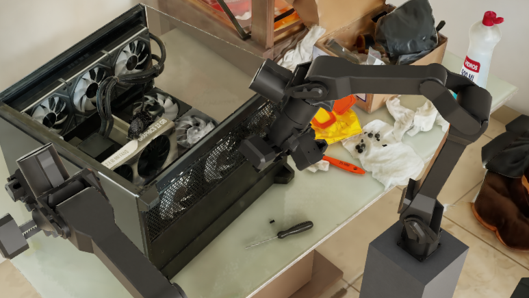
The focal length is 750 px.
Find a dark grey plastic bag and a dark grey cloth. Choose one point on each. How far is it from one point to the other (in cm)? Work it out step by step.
Dark grey plastic bag: at (395, 29), depth ≈ 179.3 cm
Dark grey cloth: at (504, 151), depth ≈ 260.8 cm
Offset in the image plane ≈ 64.3 cm
Depth offset = 260.8 - 179.3 = 81.5 cm
Total distance = √(offset in the image plane² + depth offset²) = √(64.3² + 81.5²) = 103.8 cm
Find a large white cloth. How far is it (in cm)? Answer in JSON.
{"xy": [395, 162], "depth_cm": 166.0}
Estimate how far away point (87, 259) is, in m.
1.514
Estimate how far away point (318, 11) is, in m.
1.843
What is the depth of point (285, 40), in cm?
185.0
